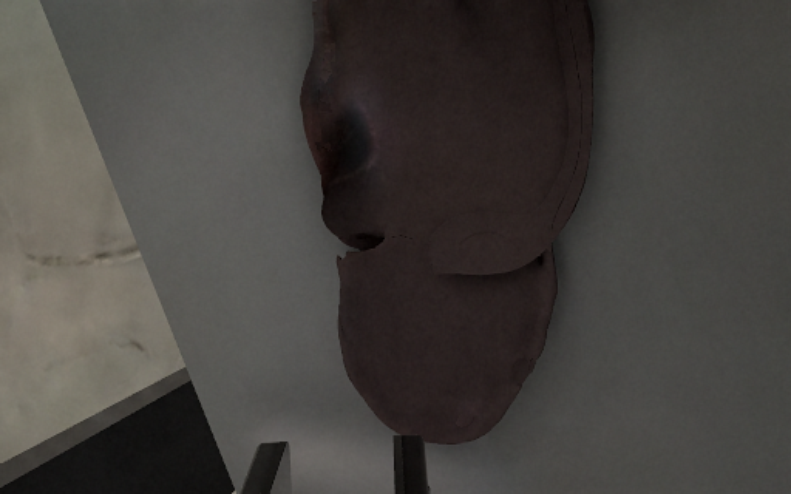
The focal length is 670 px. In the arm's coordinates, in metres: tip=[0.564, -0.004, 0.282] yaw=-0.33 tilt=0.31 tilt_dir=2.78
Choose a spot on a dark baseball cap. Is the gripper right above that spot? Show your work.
Dark baseball cap: at (467, 122)
Going straight down, the gripper lands at: (484, 298)
Offset right in the picture ≈ -0.005 m
Offset up in the picture ≈ 0.090 m
Picture right, in the arm's axes = (cos(yaw), sin(yaw)) = (cos(-0.33), sin(-0.33)) = (0.946, -0.324)
Picture up, in the arm's axes = (-sin(yaw), cos(yaw)) = (0.324, 0.946)
Move = offset right × picture right + offset up × picture up = -0.005 × (0.946, -0.324) + 0.090 × (0.324, 0.946) = (0.024, 0.087) m
Goal = tip + move = (0.564, -0.004) + (0.024, 0.087) = (0.588, 0.083) m
Length of the move = √(0.024² + 0.087²) = 0.090 m
Lined up (within 0.02 m)? 0.090 ≥ 0.02, so no
